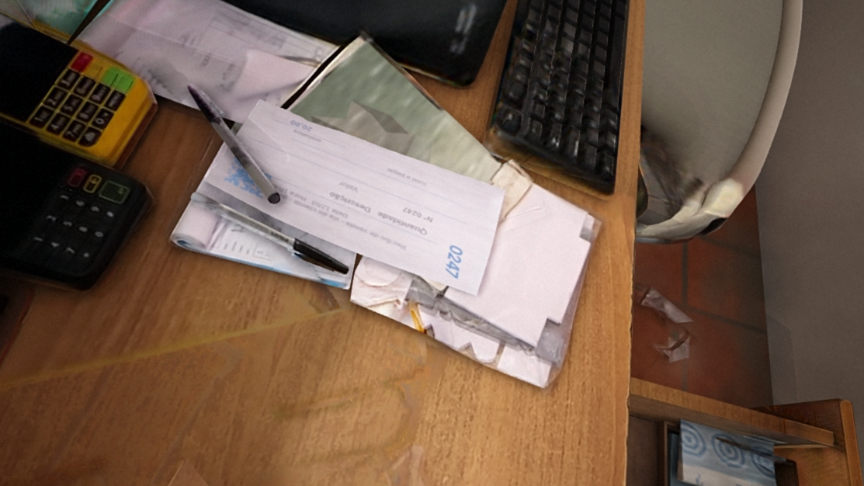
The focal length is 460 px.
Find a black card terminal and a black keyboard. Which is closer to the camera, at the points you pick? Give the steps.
Black card terminal: pixel (11, 218), depth ~ 25.6 cm
Black keyboard: pixel (543, 104), depth ~ 39.5 cm
Comparison: 25.6 < 39.5
Answer: black card terminal
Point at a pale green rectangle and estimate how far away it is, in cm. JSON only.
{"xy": [367, 74], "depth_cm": 36.5}
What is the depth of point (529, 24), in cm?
41.8
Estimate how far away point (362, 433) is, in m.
0.30
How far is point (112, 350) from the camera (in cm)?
27.8
